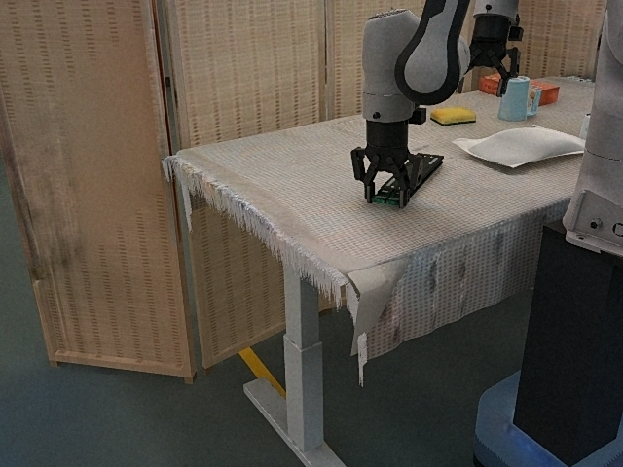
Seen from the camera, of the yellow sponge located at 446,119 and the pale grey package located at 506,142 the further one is the yellow sponge.
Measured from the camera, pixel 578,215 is 103.5 centimeters away.
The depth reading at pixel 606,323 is 106.1 centimeters.
